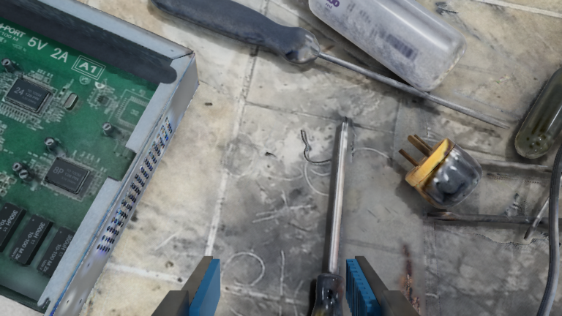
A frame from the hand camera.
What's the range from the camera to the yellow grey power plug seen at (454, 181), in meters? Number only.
0.267
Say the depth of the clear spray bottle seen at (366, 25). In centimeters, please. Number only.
29.2
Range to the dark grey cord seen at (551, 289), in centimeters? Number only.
24.8
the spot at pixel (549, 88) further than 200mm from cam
yes
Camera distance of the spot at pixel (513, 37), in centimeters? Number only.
33.8
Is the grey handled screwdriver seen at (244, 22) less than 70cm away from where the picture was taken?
yes
